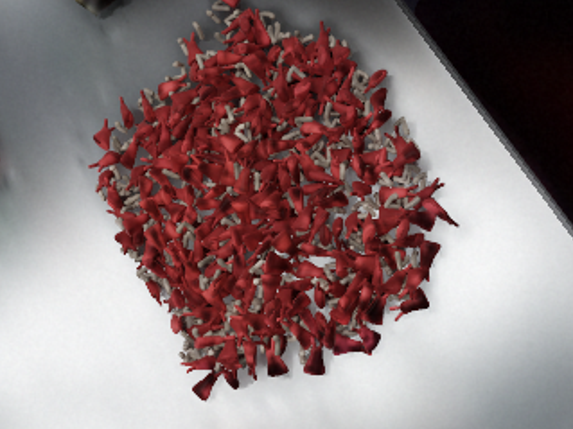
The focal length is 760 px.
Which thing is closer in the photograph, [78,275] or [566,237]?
[566,237]

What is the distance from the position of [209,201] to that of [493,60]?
0.395 meters

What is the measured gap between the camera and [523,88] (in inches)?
24.26

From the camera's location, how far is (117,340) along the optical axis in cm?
33.2

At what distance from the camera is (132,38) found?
36.2 centimetres

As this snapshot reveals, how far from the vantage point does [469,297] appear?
275 mm

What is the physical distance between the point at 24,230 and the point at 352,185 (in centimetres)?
15.9

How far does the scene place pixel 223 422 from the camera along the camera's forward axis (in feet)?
0.997

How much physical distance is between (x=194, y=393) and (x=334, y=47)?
0.150 m

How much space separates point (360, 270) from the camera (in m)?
0.287

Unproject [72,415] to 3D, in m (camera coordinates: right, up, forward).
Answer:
(-0.089, -0.085, 0.333)

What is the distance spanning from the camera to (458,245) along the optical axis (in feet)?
0.921

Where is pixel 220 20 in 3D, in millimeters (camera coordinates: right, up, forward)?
(-28, 83, 342)

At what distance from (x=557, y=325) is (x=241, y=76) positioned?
6.54 inches

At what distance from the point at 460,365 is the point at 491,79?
40.9 centimetres

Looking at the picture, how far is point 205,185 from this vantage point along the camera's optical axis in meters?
0.323

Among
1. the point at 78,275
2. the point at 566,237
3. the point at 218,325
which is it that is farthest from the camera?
the point at 78,275

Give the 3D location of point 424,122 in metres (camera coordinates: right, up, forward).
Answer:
(0.054, 0.036, 0.297)

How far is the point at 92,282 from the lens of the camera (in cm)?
34.3

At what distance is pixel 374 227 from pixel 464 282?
0.039 m

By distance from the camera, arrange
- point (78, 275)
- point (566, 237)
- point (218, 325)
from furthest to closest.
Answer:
point (78, 275), point (218, 325), point (566, 237)

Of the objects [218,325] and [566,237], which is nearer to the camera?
[566,237]
